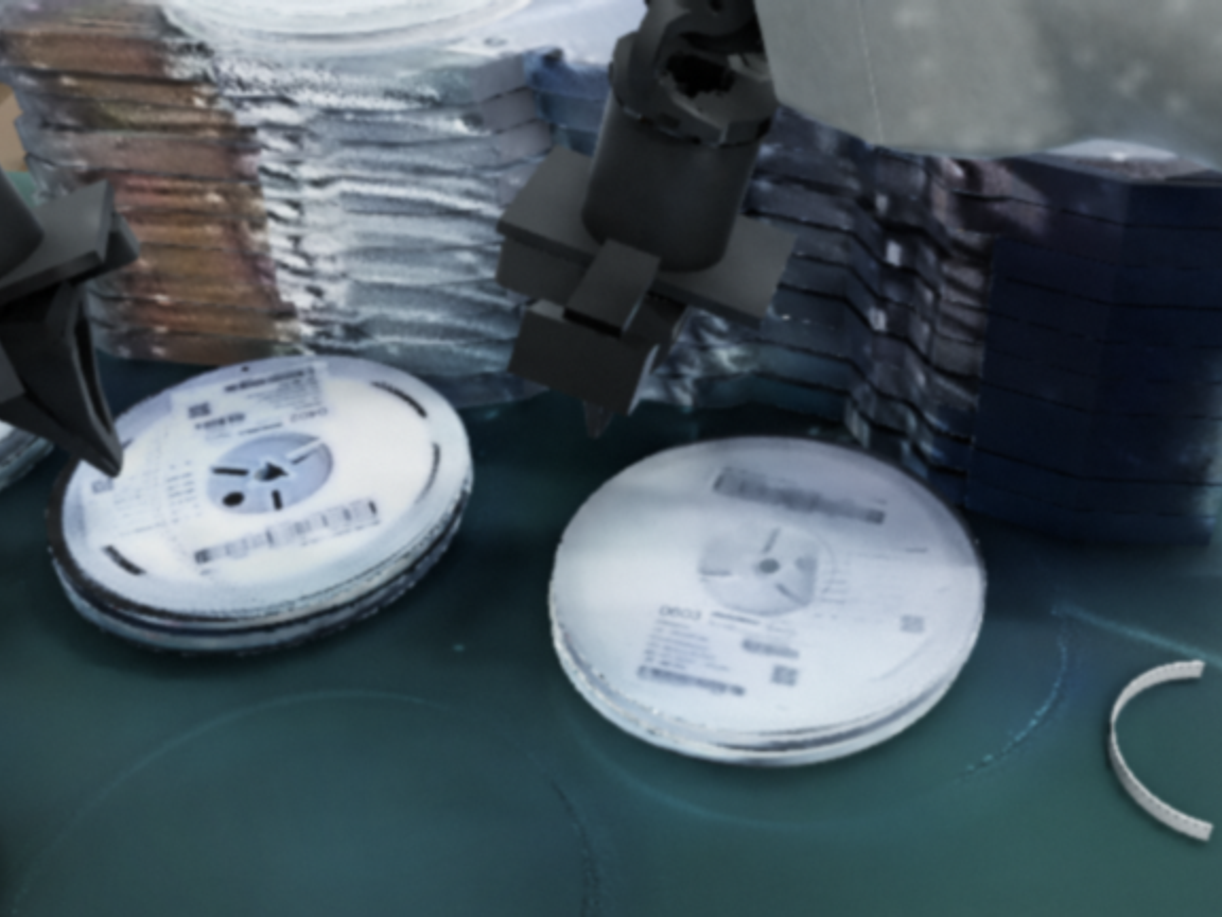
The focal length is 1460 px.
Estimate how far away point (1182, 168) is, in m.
0.555
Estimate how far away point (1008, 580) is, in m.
0.628
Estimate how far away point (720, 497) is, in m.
0.633
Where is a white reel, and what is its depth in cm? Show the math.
Position in the image: (310, 476)
Endpoints: (50, 548), (468, 444)
Size in the image = √((468 − 50)² + (548 − 444)²) = 431 px
Physical size ≈ 17.6 cm
Depth = focal length × physical size ÷ size in the image = 1460 × 17.6 ÷ 431 = 59.6 cm
